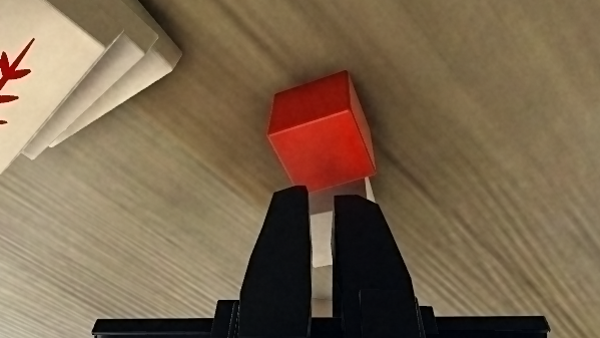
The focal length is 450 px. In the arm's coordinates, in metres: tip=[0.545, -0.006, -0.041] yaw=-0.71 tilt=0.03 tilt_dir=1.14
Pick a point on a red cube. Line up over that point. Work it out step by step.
Red cube: at (326, 134)
Spot straight below the gripper: (322, 167)
Offset right in the picture: about 0.001 m
Offset up in the picture: about 0.014 m
Picture right, in the arm's axes = (cos(yaw), sin(yaw)) = (cos(-0.71), sin(-0.71)) = (0.758, -0.652)
Picture up, in the arm's axes = (-sin(yaw), cos(yaw)) = (0.652, 0.758)
Move = offset right * picture right + offset up * picture up = 0.001 * (0.758, -0.652) + 0.014 * (0.652, 0.758) = (0.010, 0.010) m
Target = tip + move = (0.545, -0.006) + (0.010, 0.010) = (0.555, 0.004) m
Length of the move = sqrt(0.010^2 + 0.010^2) = 0.014 m
Lined up already (within 0.02 m)? 0.014 < 0.02, so yes
